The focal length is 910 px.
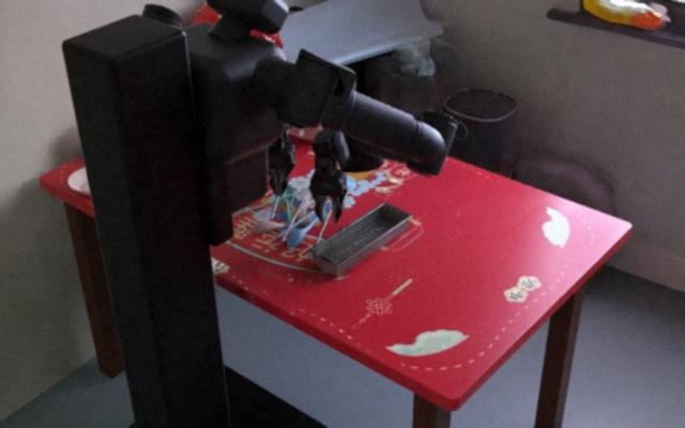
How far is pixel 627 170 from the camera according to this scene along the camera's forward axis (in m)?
3.179

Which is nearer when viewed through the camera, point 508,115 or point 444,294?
point 444,294

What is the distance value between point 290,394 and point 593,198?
1.218m

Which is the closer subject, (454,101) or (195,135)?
(195,135)

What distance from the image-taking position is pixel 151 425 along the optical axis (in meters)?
2.091

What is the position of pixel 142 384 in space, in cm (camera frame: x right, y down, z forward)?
(-44.5, 38.0, 202.5)

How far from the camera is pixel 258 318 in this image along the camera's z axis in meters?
3.179

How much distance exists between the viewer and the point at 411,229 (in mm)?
2309

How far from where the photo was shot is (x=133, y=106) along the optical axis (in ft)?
5.312

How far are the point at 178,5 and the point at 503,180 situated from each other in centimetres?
114.5

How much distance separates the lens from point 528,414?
277.9 cm

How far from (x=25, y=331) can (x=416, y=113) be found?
1485mm

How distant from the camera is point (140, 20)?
5.568ft

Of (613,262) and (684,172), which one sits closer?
(684,172)

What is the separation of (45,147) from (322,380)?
111.5cm

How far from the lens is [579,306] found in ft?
8.065

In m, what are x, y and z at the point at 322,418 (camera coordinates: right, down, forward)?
(-0.060, 0.626, 2.776)
